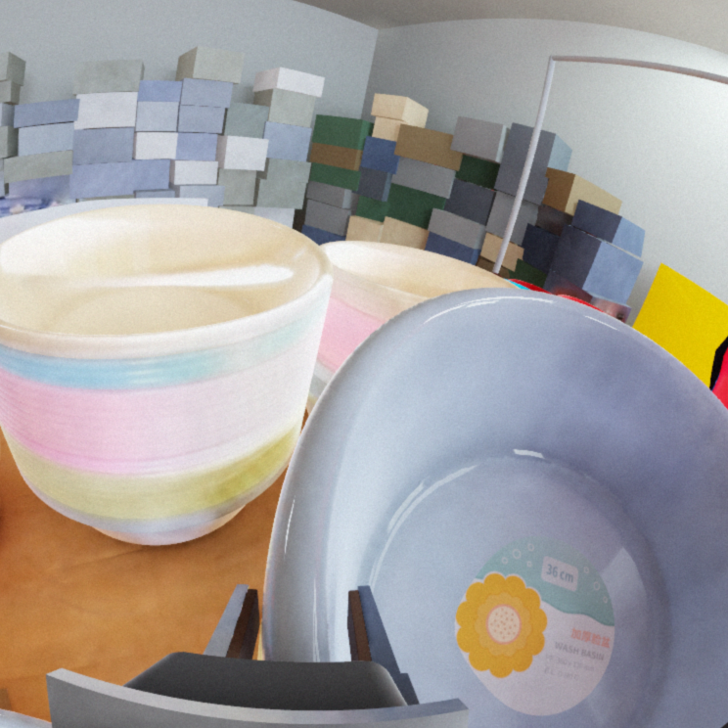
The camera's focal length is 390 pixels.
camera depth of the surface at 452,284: 766 mm
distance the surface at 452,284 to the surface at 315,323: 483 mm
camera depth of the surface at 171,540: 397 mm
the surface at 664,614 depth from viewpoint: 203 mm
